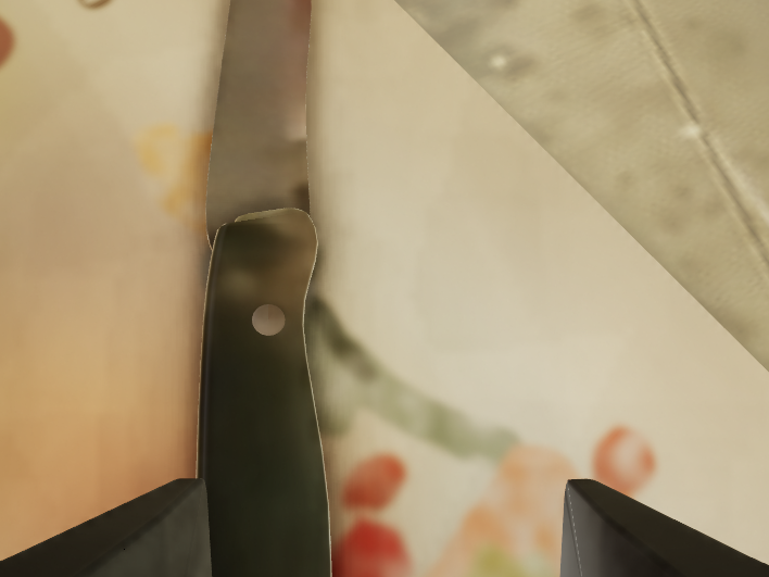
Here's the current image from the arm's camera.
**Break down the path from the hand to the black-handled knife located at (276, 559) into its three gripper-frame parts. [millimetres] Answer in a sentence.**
Shift 17 mm left, 32 mm down and 41 mm forward.

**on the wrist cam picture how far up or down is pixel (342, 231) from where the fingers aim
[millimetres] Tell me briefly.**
Estimate: 3 mm up.

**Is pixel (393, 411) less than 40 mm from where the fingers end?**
No

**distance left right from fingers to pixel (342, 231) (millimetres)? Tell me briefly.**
Probably 9 mm left.

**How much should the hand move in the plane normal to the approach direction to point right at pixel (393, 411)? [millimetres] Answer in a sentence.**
In gripper coordinates, pointing the fingers straight at pixel (393, 411) calls for a shift of 1 mm right and 24 mm down.

